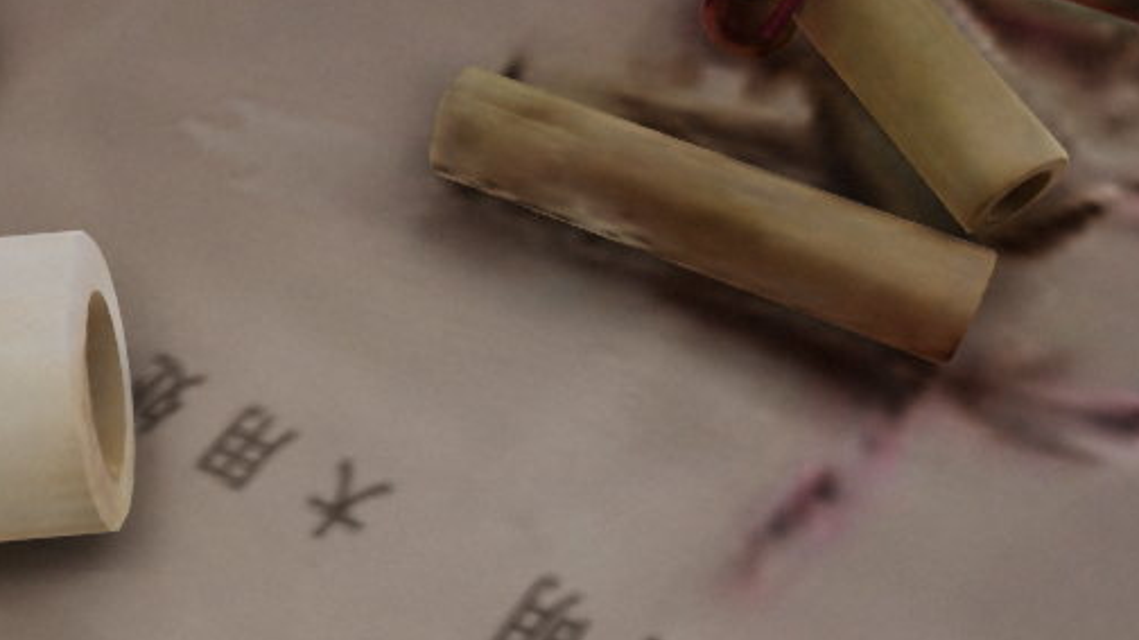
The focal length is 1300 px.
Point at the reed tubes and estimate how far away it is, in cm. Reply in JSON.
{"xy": [505, 127], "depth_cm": 15.4}
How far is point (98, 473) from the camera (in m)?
0.12
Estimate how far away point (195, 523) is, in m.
0.14
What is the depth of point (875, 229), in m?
0.14
